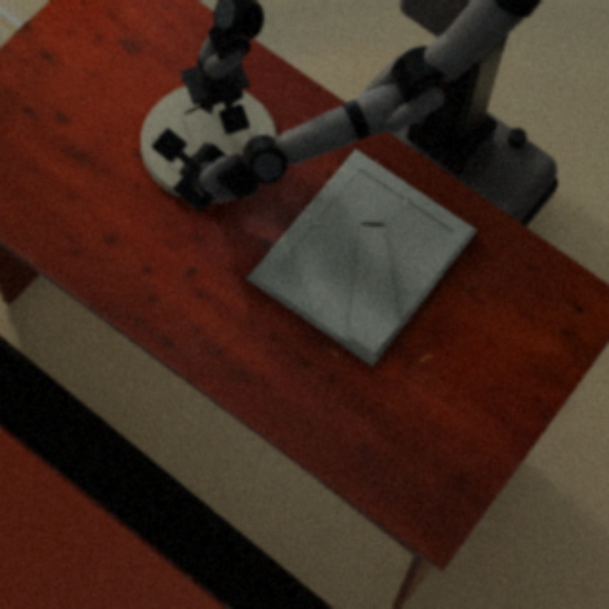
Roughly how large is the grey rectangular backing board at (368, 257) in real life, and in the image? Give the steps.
Actual size ≈ 20.0 cm
Opposite edges: (320, 217), (407, 289)
Size in pixels = √((407 − 320)² + (289 − 217)²) = 113 px
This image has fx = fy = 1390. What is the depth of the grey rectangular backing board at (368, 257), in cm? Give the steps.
Distance = focal length × actual size / size in pixels = 1390 × 20.0 / 113 = 246.0 cm
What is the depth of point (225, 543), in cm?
288.2
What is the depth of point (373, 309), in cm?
235.9
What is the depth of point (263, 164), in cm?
220.1
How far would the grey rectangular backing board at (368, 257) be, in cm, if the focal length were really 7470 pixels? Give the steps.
Distance = focal length × actual size / size in pixels = 7470 × 20.0 / 113 = 1322.1 cm
